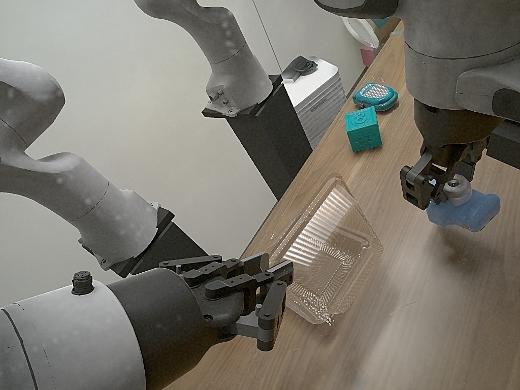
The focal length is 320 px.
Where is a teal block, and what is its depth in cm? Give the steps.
Pixel: (363, 122)
Opposite edges: (358, 110), (367, 148)
Size in the image = sqrt((367 - 358)**2 + (148 - 110)**2) = 39 px
True size ~ 7.5 cm
Distance from the camera = focal length * true size / size in the image = 320 * 7.5 / 39 = 61.5 cm
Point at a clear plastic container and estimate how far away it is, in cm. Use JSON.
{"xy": [335, 231], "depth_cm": 33.6}
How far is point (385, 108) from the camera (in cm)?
64.4
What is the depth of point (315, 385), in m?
0.398
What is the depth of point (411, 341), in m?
0.383
